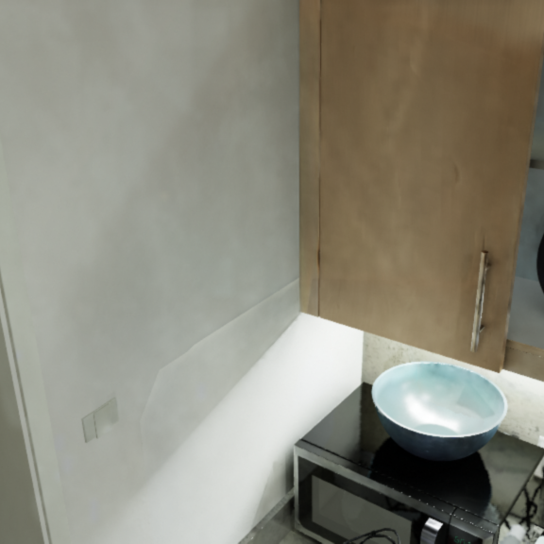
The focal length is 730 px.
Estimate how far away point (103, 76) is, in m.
1.02
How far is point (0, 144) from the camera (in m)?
0.91
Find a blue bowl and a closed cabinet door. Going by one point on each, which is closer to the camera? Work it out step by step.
Blue bowl: at (439, 396), depth ≈ 176.7 cm
Closed cabinet door: at (463, 72), depth ≈ 122.3 cm
Compare the depths: 122.3 < 176.7
Closer to the camera: closed cabinet door
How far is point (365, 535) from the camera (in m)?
1.56
